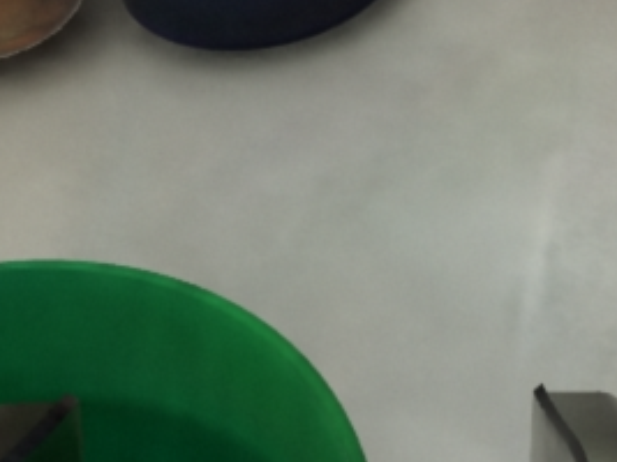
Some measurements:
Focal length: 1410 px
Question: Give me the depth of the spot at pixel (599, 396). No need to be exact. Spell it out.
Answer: Ten centimetres.

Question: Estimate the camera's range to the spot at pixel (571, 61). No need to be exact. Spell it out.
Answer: Thirty-two centimetres.

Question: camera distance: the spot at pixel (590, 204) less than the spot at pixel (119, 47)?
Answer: Yes.

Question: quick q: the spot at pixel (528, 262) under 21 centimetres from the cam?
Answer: No.

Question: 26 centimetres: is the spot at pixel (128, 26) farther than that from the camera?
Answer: Yes.

